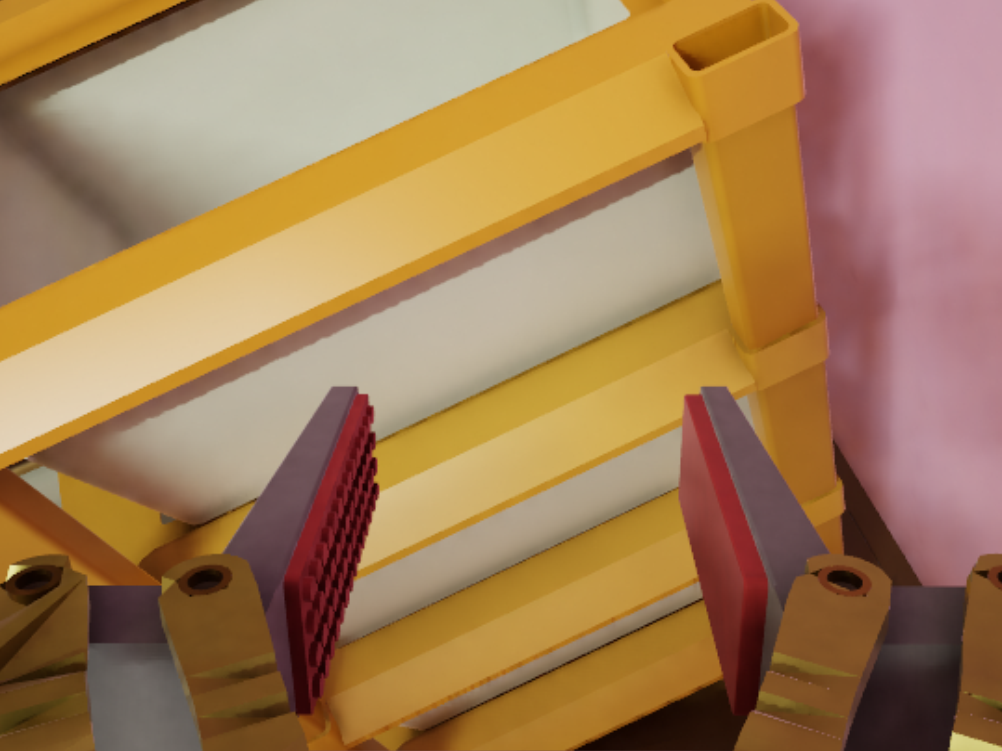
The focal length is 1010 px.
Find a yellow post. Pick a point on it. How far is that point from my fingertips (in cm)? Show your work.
Where the fingertips would meet: pixel (529, 442), depth: about 18.4 cm
Yellow post: pixel (753, 248), depth: about 36.7 cm
Forward = object depth - fingertip depth = 36.7 - 18.4 = 18.3 cm
Right of the fingertips: about 8.0 cm
Down from the fingertips: about -4.7 cm
Straight-line distance = sqrt(forward^2 + right^2 + down^2) = sqrt(18.3^2 + 8.0^2 + (-4.7)^2) = 20.5 cm
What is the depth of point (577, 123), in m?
0.313
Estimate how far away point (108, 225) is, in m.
0.539
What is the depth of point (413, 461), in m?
0.424
